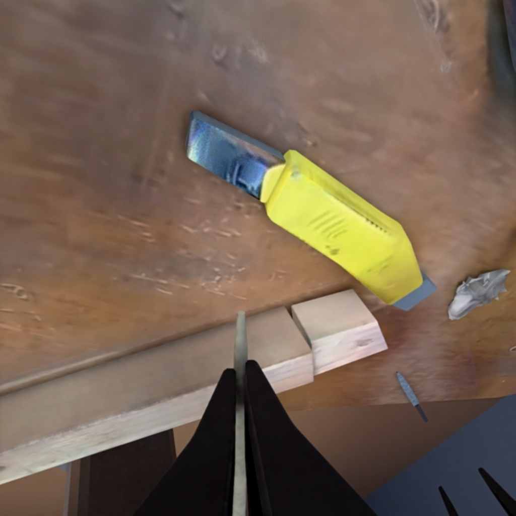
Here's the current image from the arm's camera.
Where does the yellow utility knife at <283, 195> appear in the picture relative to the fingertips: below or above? Above.
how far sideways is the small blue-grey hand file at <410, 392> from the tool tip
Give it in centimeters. 15.6 centimeters to the right.
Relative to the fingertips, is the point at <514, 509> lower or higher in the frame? Lower.
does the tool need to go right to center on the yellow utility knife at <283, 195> Yes.
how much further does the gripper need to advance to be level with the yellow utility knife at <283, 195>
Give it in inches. 2.6 inches.
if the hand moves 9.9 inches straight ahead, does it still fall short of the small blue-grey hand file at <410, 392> No.
